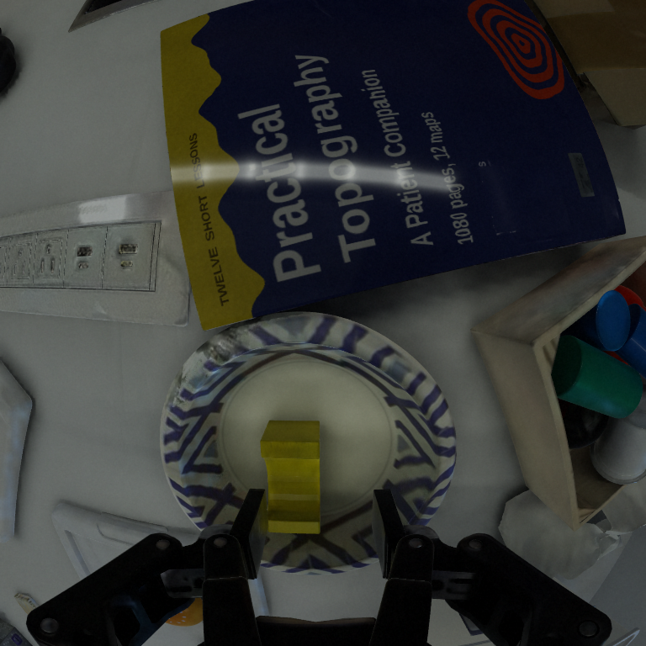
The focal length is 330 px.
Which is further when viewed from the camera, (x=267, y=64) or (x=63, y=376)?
(x=63, y=376)

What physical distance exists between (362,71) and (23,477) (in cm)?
40.7

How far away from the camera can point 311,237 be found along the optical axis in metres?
0.131

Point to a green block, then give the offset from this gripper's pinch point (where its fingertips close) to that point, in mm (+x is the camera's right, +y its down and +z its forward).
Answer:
(576, 364), offset (111, -63, -20)

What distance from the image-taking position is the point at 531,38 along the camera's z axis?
0.118 meters

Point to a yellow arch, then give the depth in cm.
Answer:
(289,489), 16.4 cm

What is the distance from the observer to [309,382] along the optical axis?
0.584 feet

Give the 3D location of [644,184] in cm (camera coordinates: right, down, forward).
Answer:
(28.5, -12.2, 16.8)

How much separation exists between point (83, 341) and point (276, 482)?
0.156 m

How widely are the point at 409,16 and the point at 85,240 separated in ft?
0.792

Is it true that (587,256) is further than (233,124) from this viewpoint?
Yes

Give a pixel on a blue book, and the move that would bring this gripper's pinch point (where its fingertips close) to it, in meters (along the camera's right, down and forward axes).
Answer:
[267, 109], offset (-0.024, -0.179, -0.004)

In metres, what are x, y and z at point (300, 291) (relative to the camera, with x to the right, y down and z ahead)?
(-0.009, -0.013, 0.134)

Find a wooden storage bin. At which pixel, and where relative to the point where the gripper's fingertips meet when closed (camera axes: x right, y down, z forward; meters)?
(532, 352), offset (0.089, -0.069, -0.013)

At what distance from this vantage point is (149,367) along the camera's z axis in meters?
0.180

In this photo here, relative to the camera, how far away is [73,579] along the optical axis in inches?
7.79

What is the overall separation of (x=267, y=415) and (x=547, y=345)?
149 millimetres

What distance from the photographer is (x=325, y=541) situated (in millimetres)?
163

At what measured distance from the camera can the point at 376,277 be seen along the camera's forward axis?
133 mm

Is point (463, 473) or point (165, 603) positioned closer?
point (165, 603)

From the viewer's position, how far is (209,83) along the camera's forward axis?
124 millimetres
